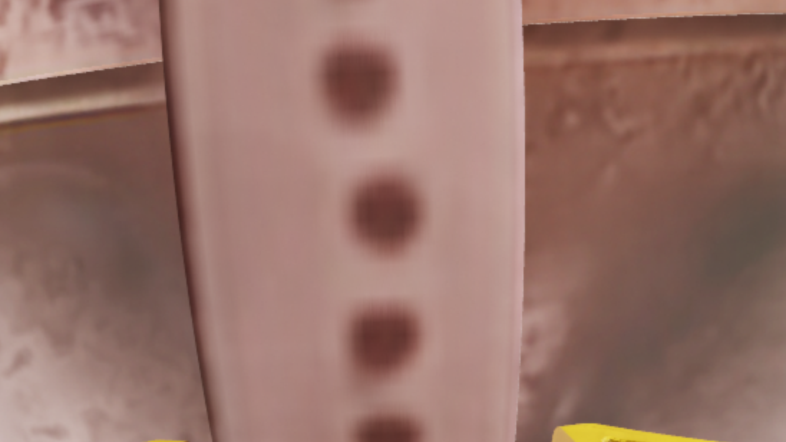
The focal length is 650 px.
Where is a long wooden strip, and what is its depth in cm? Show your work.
Pixel: (317, 287)
Opposite edges: (178, 214), (524, 195)
Size in pixels = √((524 - 178)² + (214 - 195)²) = 347 px
True size ≈ 3.0 cm
Distance from the camera = focal length · true size / size in pixels = 650 · 3.0 / 347 = 5.6 cm
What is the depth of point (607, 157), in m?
0.197
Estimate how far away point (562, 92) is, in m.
0.194
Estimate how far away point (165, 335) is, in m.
0.216
